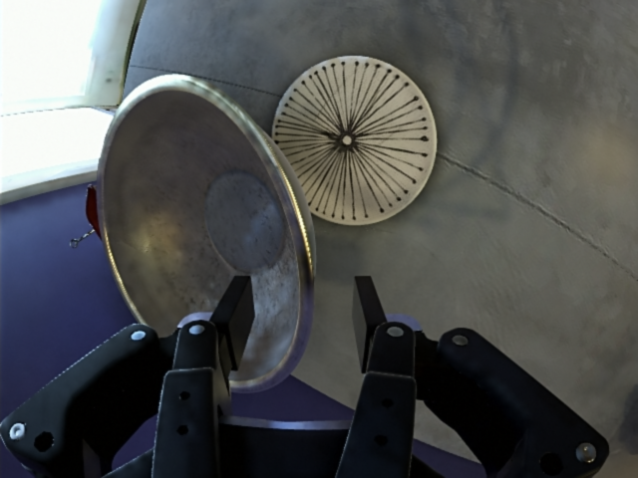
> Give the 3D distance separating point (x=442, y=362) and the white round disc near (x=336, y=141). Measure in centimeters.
13.4
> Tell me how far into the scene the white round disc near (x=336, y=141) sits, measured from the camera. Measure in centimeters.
16.7
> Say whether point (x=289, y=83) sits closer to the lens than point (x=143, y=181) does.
yes
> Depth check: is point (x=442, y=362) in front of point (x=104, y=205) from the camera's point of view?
yes
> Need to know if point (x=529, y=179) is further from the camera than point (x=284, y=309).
no
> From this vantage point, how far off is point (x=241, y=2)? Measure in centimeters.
16.6
